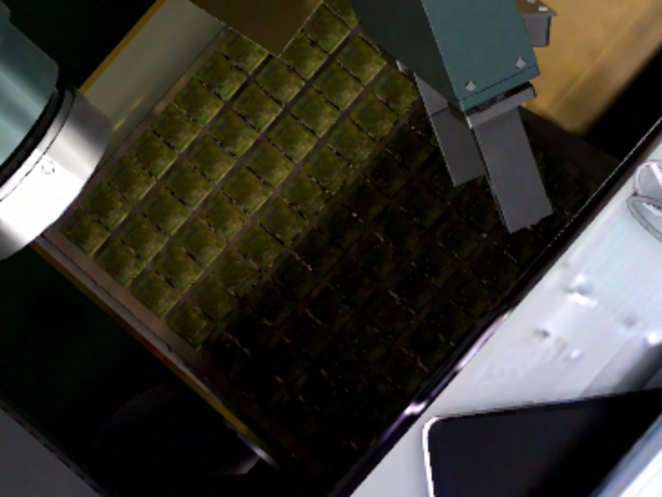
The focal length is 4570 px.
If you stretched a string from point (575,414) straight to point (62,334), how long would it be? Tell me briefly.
It comes to 2.4 feet.
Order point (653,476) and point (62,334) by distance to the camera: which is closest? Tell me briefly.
It looks like point (653,476) is nearer.
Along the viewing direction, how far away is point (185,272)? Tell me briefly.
About 9.2 feet from the camera.
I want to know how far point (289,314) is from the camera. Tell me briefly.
Around 9.2 feet.
